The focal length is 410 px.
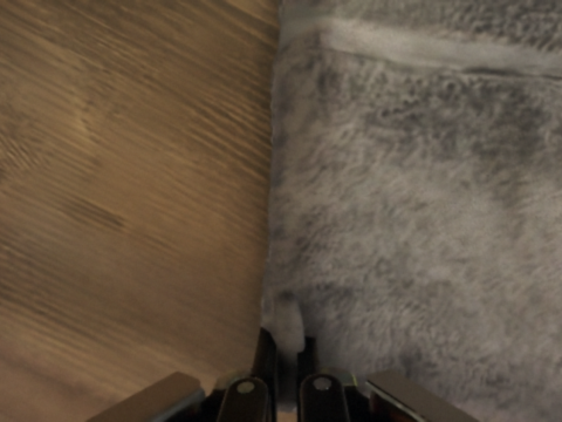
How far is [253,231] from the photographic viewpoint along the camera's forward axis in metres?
0.169

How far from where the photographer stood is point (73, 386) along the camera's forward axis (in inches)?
7.62

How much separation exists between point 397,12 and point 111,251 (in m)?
0.143

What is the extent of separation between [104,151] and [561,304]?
0.594ft

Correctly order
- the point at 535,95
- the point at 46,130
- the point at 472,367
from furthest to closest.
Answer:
the point at 46,130 > the point at 472,367 > the point at 535,95

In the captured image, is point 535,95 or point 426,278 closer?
point 535,95

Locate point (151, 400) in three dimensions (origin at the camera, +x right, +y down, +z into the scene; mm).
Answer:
(-33, 48, 106)

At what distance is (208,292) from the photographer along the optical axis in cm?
17.7

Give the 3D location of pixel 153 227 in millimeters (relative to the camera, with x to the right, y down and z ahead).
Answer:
(-53, 7, 174)

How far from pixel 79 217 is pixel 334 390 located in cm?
12.7

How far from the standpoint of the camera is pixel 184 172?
6.59 inches

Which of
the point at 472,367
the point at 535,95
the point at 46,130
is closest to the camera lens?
the point at 535,95

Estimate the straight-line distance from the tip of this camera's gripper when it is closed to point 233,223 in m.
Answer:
0.055

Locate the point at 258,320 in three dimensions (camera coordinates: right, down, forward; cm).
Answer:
(-1.0, 4.7, 17.7)

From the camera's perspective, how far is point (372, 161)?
13.4 cm

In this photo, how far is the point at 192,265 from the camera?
6.89 inches

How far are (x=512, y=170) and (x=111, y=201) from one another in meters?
0.151

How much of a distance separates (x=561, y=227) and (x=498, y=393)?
2.54 inches

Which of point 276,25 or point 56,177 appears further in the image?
point 56,177

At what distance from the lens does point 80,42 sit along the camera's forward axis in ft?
0.530

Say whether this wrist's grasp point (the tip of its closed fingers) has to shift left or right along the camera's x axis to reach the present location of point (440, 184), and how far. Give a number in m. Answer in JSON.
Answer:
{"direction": "right", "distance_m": 0.051}

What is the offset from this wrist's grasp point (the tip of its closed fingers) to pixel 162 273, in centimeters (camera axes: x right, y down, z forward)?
(-5.3, -2.8, 1.3)

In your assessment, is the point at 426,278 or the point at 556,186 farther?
the point at 426,278

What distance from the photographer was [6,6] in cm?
16.2

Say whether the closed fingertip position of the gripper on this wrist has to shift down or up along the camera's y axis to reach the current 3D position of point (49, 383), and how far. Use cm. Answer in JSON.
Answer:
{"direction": "down", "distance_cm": 2.5}

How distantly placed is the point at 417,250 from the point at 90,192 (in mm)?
133

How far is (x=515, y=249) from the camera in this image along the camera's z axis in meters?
0.139
